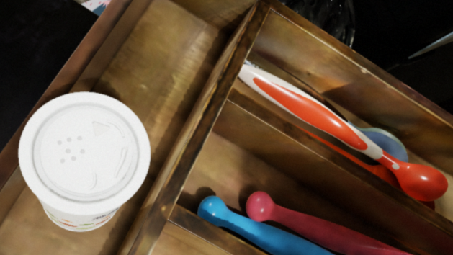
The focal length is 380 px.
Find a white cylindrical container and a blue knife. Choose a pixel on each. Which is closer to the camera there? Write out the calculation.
White cylindrical container: at (80, 169), depth ~ 12.5 cm
Blue knife: at (251, 230), depth ~ 21.5 cm
Comparison: 12.5 < 21.5
Closer to the camera: white cylindrical container
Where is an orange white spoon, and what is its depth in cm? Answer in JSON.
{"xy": [427, 186], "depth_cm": 24.8}
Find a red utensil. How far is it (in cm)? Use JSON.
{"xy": [362, 248], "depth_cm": 23.4}
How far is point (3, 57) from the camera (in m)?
0.21
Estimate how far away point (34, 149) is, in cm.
12.4
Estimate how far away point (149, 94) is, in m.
0.23
